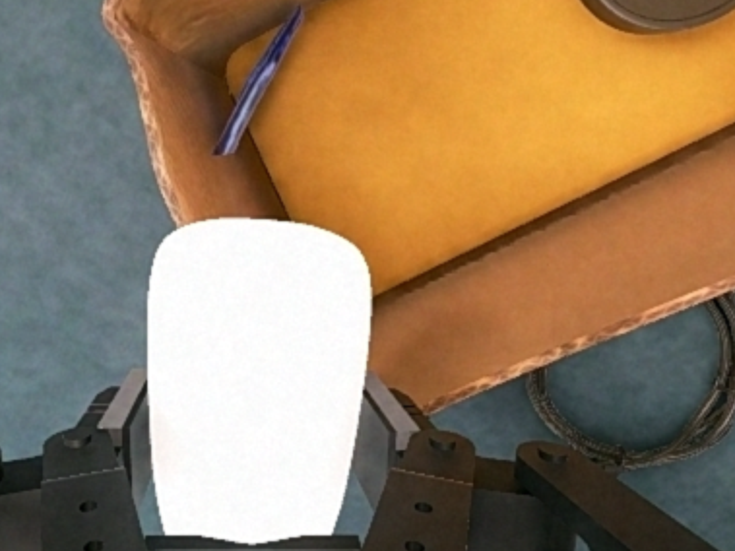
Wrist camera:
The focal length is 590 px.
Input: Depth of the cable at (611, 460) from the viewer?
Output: 348mm
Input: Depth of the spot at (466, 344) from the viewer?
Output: 203mm
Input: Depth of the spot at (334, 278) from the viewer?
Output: 118mm
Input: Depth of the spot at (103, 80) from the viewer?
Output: 301mm
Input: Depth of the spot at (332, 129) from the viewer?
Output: 250mm
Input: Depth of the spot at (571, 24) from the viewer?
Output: 248mm
